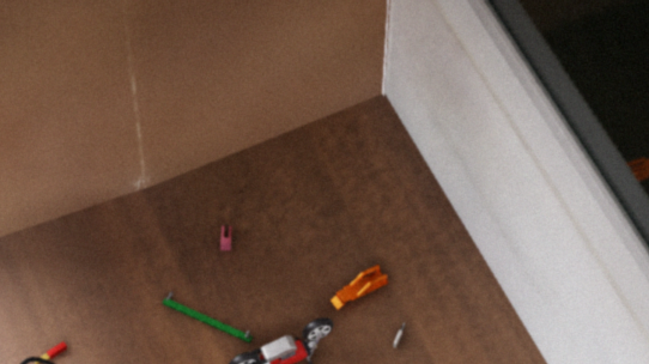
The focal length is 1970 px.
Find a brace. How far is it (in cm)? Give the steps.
Position in the image: (168, 303)
Opposite edges: (166, 297), (251, 340)
Span in pixels = sqrt((251 - 166)**2 + (340 - 297)**2) = 95 px
Physical span ~ 14.4 cm
Depth = focal length * physical span / span in pixels = 1970 * 14.4 / 95 = 298.6 cm
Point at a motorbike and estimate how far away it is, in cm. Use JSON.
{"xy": [321, 328], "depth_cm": 278.8}
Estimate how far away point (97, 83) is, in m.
2.721
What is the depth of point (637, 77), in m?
2.335
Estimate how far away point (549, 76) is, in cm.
258.1
